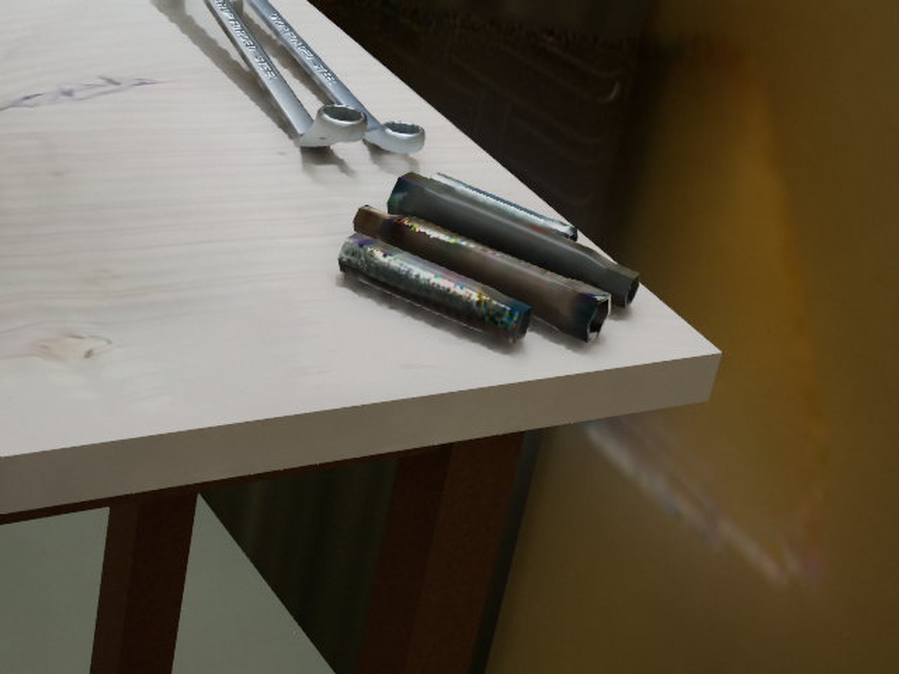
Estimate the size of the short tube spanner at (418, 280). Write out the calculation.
Real span ≈ 8.8 cm
Edge pixels: (341, 248), (527, 327)
Span in pixels = √((527 - 341)² + (327 - 248)²) = 202 px
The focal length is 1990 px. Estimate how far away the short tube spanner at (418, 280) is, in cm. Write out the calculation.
Depth = focal length · real span / span in pixels = 1990 · 8.8 / 202 = 86.7 cm
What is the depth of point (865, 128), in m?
1.159
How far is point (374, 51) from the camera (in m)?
1.602
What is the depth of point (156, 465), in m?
0.738
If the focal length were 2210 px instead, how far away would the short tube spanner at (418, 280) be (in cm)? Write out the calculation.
Depth = focal length · real span / span in pixels = 2210 · 8.8 / 202 = 96.3 cm
